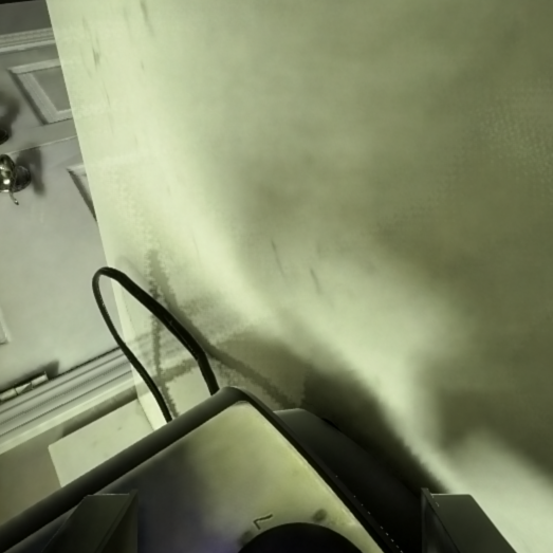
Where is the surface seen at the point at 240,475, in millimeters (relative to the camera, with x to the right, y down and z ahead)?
(-8, 41, 103)

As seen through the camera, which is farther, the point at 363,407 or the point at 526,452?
the point at 363,407

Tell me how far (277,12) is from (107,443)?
23.01 inches

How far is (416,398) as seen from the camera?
0.10m

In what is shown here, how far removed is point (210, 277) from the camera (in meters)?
0.18

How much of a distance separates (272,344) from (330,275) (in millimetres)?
53

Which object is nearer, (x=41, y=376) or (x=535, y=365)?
(x=535, y=365)

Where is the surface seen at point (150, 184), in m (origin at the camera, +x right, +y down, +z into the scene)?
(-0.055, -0.040, 0.202)

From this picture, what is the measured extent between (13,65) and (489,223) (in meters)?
1.32

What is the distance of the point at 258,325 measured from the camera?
0.518 feet

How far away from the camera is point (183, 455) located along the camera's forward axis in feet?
0.37

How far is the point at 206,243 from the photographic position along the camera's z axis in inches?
6.70

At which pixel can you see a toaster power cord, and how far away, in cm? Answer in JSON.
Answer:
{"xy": [191, 346], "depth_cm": 23.3}

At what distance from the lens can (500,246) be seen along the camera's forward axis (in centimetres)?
6.6

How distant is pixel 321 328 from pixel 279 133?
0.05 meters

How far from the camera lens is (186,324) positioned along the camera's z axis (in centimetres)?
24.3

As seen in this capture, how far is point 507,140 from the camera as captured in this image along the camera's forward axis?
0.06 meters

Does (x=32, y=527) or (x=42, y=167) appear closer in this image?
(x=32, y=527)
